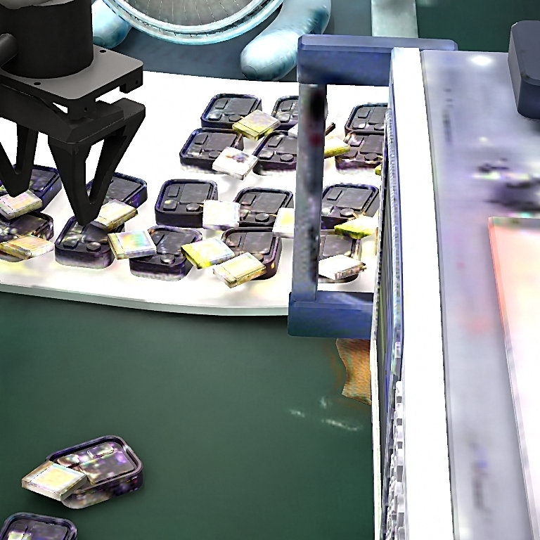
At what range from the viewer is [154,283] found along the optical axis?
110.7 cm

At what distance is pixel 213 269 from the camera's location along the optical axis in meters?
1.083

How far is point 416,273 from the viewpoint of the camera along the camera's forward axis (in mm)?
625

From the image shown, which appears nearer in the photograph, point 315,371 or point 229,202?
point 315,371

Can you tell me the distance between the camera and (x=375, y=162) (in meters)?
1.193

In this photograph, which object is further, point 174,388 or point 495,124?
point 174,388

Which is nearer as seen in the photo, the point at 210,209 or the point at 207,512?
the point at 207,512

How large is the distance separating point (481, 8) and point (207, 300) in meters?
0.573

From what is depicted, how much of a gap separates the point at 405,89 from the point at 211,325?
1.196 ft

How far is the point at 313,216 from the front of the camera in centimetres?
85.1

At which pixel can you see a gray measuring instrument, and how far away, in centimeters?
[463, 394], 56.2 centimeters

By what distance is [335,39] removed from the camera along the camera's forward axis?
31.66 inches

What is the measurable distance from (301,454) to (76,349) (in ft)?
0.567

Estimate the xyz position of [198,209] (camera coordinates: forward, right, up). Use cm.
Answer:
(116.3, -5.0, 4.2)

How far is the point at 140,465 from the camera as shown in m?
0.944

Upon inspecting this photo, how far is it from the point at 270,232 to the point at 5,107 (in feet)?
0.745

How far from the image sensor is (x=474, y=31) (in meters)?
1.495

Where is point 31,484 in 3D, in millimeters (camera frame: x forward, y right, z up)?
(922, -131, -118)

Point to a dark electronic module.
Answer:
(74, 466)
